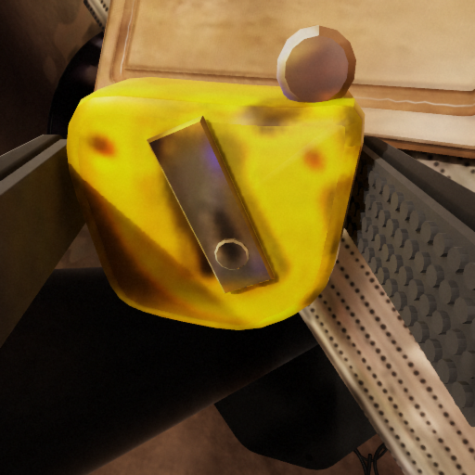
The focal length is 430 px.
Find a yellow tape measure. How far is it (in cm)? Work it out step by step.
Position in the image: (265, 227)
Opposite edges: (90, 234), (360, 154)
Span in pixels = √((360 - 90)² + (234 - 154)²) = 282 px
Physical span ≈ 5.7 cm
Depth = focal length × physical span / span in pixels = 430 × 5.7 / 282 = 8.7 cm
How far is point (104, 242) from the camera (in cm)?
9.3
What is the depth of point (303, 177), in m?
0.081
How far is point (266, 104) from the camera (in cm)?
7.9
